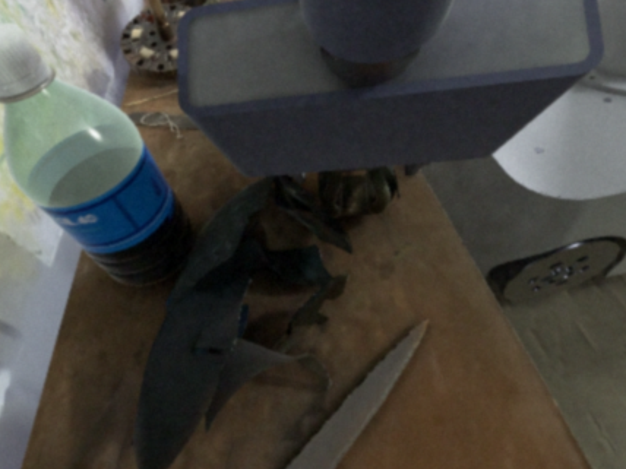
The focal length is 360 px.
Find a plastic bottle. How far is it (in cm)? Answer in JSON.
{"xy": [125, 221], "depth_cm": 23.4}
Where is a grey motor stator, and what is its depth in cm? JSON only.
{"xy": [146, 57], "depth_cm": 48.8}
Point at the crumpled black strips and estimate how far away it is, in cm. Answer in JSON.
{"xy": [186, 352], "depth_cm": 19.2}
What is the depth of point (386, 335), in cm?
24.1
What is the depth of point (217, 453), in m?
0.21
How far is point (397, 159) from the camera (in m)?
0.20
